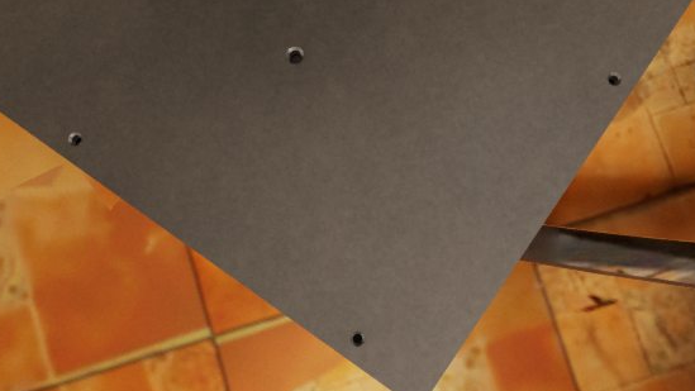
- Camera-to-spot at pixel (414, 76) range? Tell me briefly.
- Depth: 54.3 cm.
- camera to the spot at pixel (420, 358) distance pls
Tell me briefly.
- Its depth is about 50.8 cm.
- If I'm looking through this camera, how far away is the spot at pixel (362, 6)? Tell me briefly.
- Roughly 55.3 cm.
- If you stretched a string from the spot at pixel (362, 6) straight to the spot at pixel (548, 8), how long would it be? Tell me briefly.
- roughly 13.4 cm
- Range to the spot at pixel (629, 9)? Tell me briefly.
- Its depth is about 54.9 cm.
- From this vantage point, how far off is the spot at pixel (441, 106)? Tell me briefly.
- Its depth is about 53.9 cm.
